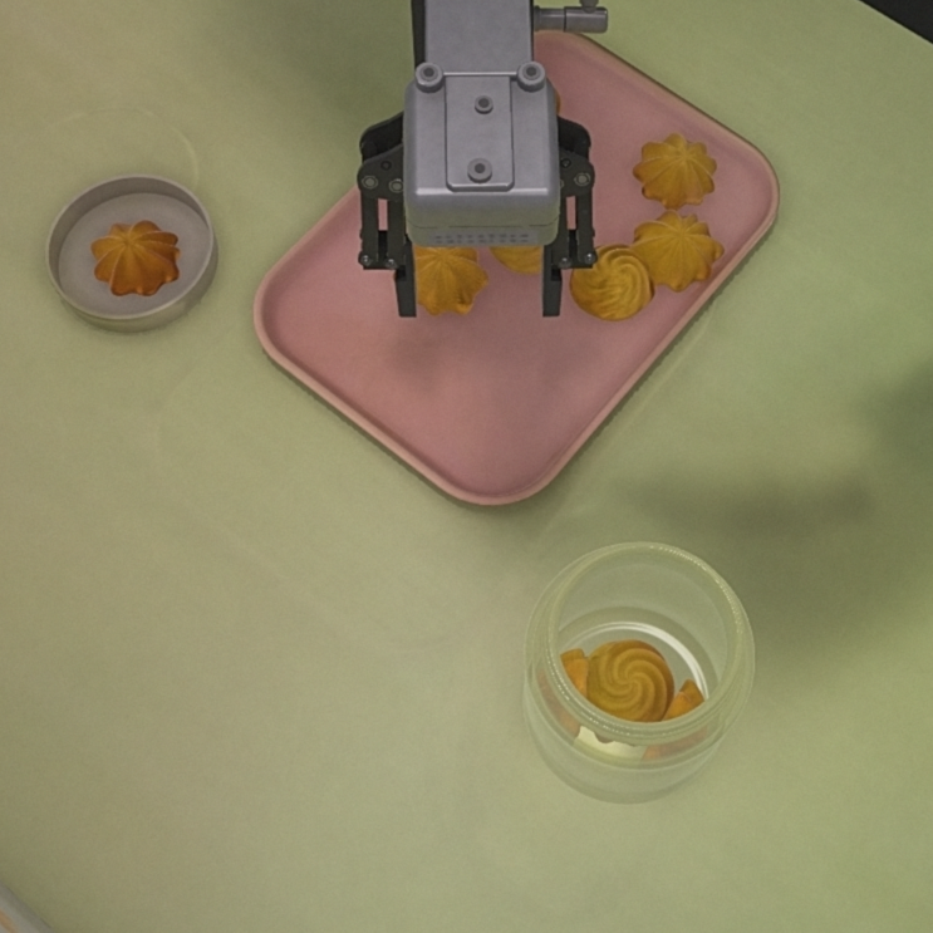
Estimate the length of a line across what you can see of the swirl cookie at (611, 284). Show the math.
Actual span ≈ 3.9 cm
Opposite edges: (585, 311), (640, 256)
Span in pixels = √((640 − 585)² + (311 − 256)²) = 78 px
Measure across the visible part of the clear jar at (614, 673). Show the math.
Actual span ≈ 8.3 cm
Opposite edges: (525, 673), (753, 673)
Span in pixels = 753 − 525 = 228 px
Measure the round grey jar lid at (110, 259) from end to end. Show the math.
Actual span ≈ 8.1 cm
Opposite edges: (50, 280), (213, 226)
Span in pixels = √((213 − 50)² + (280 − 226)²) = 172 px
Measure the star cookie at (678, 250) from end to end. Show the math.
Actual span ≈ 3.9 cm
Opposite edges: (655, 219), (702, 281)
Span in pixels = √((702 − 655)² + (281 − 219)²) = 78 px
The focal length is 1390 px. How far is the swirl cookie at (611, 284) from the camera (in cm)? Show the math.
Distance = focal length × actual span / span in pixels = 1390 × 3.9 / 78 = 69.5 cm
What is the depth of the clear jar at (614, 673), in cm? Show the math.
Distance = focal length × actual span / span in pixels = 1390 × 8.3 / 228 = 50.6 cm
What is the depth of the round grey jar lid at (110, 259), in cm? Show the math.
Distance = focal length × actual span / span in pixels = 1390 × 8.1 / 172 = 65.5 cm
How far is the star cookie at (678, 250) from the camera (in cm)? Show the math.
Distance = focal length × actual span / span in pixels = 1390 × 3.9 / 78 = 69.5 cm
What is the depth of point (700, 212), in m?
0.694
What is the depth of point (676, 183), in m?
0.687
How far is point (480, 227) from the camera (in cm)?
38.9
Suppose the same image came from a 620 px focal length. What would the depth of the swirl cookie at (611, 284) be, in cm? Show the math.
Distance = focal length × actual span / span in pixels = 620 × 3.9 / 78 = 31.0 cm
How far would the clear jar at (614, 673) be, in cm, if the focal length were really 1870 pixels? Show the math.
Distance = focal length × actual span / span in pixels = 1870 × 8.3 / 228 = 68.1 cm
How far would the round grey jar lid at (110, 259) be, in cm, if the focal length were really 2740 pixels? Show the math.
Distance = focal length × actual span / span in pixels = 2740 × 8.1 / 172 = 129.0 cm
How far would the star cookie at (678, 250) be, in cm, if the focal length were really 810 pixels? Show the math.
Distance = focal length × actual span / span in pixels = 810 × 3.9 / 78 = 40.5 cm
